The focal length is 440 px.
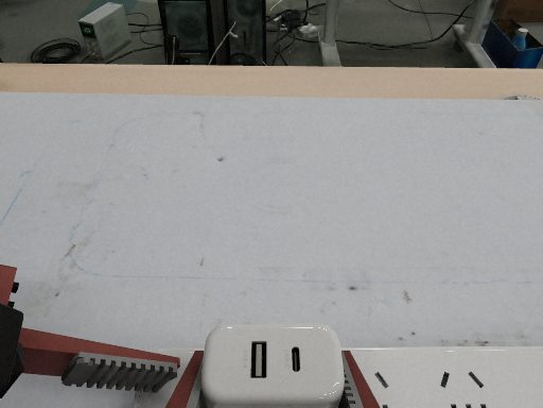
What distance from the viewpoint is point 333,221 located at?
0.301 m

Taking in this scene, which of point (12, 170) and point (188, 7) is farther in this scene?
point (188, 7)

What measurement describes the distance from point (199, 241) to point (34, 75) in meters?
0.327

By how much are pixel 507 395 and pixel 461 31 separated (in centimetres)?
185.2

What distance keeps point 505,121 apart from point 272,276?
0.858 ft

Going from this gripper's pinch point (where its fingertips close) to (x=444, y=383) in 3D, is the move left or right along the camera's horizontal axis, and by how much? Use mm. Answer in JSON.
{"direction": "right", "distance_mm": 78}

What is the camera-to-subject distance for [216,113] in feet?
1.291

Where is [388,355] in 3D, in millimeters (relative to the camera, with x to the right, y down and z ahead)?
(54, 70, 203)

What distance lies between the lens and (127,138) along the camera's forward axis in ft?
1.205

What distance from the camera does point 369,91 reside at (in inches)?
17.80

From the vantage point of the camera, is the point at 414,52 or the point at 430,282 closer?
the point at 430,282

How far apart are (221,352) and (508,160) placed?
0.971 feet

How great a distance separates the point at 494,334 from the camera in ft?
0.793

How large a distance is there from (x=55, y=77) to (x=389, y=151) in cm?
36.4

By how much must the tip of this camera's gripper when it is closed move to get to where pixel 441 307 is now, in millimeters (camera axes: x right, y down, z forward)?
(98, -7, 81)

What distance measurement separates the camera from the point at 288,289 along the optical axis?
10.32 inches

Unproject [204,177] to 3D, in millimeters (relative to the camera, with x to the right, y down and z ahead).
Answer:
(-51, -20, 332)

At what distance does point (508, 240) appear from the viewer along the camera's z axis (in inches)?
11.35

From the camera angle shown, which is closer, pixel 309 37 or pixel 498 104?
pixel 498 104

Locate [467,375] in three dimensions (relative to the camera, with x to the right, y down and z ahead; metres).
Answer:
(0.088, 0.077, 0.196)

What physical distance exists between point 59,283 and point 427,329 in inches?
8.58

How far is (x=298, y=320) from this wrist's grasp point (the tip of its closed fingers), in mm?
77

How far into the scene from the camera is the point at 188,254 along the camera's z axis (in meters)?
0.281

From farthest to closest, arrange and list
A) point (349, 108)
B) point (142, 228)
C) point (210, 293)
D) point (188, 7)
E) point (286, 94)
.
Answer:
point (188, 7)
point (286, 94)
point (349, 108)
point (142, 228)
point (210, 293)

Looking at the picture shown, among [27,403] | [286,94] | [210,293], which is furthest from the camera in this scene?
[286,94]

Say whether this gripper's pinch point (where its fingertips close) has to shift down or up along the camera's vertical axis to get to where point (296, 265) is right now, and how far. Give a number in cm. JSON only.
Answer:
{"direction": "up", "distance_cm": 2.9}

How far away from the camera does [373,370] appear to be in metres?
0.198
